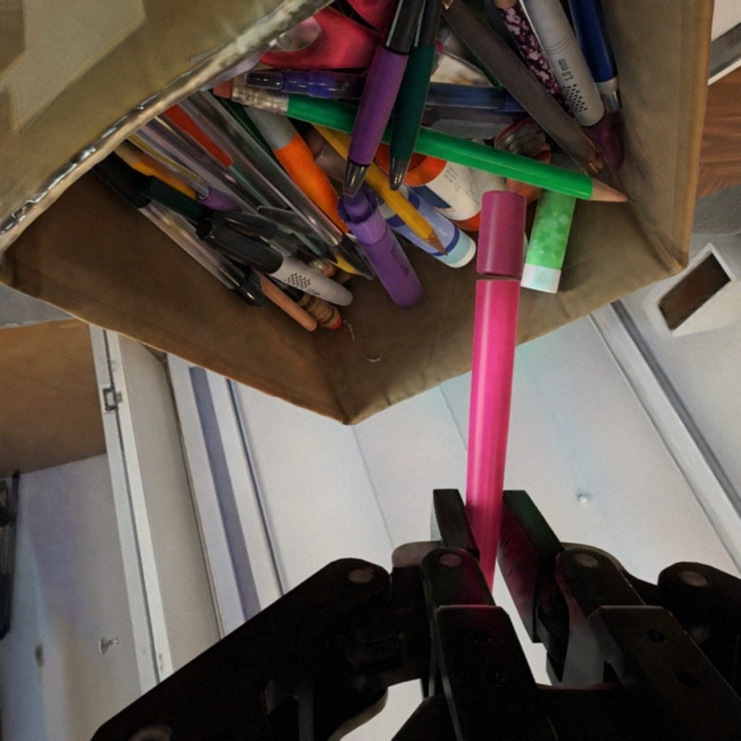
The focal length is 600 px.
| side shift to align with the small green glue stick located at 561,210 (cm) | 7 to the right |
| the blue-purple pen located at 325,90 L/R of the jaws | left |
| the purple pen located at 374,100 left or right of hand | left |
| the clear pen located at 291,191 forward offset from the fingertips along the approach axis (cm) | 9 |
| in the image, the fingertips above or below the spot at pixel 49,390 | below |
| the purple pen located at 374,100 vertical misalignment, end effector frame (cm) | 12 up |
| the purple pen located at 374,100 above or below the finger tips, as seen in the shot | above |
